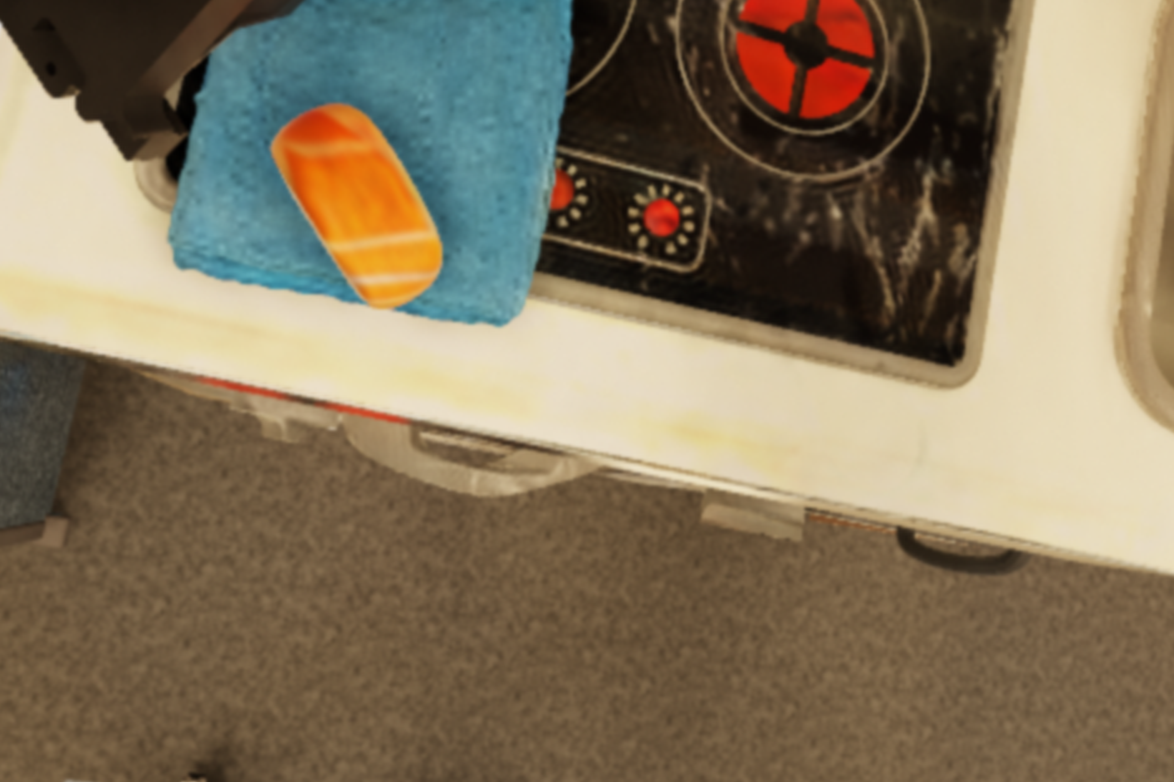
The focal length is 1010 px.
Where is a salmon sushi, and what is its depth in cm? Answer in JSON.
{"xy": [350, 187], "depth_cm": 26.6}
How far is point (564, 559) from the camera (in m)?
1.008
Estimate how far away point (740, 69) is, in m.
0.331
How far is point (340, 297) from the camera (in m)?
0.299
